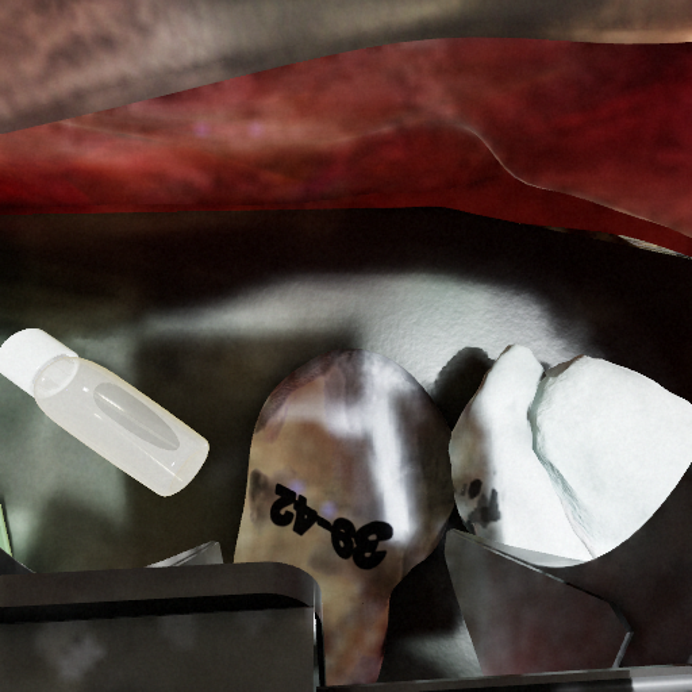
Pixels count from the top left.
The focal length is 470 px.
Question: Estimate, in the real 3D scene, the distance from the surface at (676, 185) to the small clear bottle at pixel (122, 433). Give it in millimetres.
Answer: About 206 millimetres

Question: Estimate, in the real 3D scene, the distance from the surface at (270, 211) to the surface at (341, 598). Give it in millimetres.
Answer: About 170 millimetres

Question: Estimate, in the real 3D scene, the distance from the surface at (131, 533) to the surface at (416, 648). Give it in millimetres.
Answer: About 132 millimetres

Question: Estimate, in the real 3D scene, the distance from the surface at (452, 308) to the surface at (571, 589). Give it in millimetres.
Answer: About 141 millimetres

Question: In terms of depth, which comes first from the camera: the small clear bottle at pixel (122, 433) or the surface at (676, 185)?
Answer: The surface at (676, 185)

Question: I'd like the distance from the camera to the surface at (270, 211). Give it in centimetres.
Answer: About 23 centimetres

